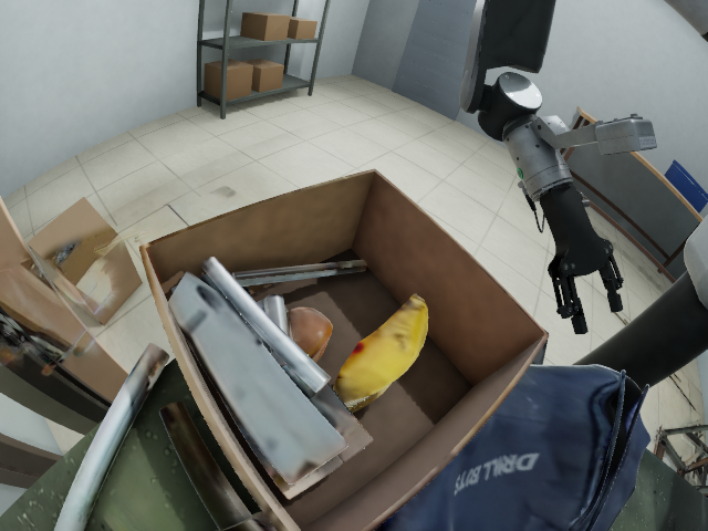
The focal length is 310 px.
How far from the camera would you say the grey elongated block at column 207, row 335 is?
around 12.5cm
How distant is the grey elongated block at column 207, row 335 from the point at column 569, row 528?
around 21.7cm
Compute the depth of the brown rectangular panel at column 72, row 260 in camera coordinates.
around 71.9cm
